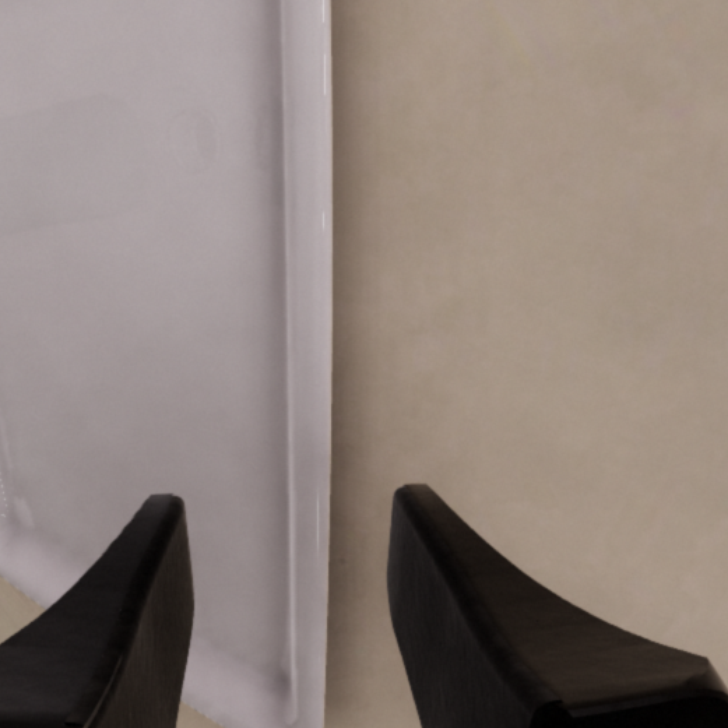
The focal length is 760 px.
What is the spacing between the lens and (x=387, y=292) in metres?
0.17

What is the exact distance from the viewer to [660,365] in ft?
0.45

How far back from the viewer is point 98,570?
95 millimetres

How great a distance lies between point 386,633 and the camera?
201 millimetres

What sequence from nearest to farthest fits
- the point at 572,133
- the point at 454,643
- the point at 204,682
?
the point at 454,643 → the point at 572,133 → the point at 204,682

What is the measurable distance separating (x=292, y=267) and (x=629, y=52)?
7.9 centimetres

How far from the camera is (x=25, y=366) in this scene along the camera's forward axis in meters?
0.25

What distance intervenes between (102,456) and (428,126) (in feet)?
0.52

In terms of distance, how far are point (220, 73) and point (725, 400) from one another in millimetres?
129

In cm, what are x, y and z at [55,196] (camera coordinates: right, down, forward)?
(-9.2, -5.2, 21.3)

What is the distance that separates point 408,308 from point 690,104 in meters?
0.07

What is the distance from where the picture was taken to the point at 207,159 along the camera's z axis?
0.18 metres

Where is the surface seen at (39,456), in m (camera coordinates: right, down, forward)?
(-0.122, 0.035, 0.267)

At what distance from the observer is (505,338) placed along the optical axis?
0.15 m

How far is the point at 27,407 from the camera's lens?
261 mm

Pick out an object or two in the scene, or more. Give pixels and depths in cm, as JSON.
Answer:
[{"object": "white tray", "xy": [88, 155], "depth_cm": 19.9}]

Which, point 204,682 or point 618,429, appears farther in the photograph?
point 204,682
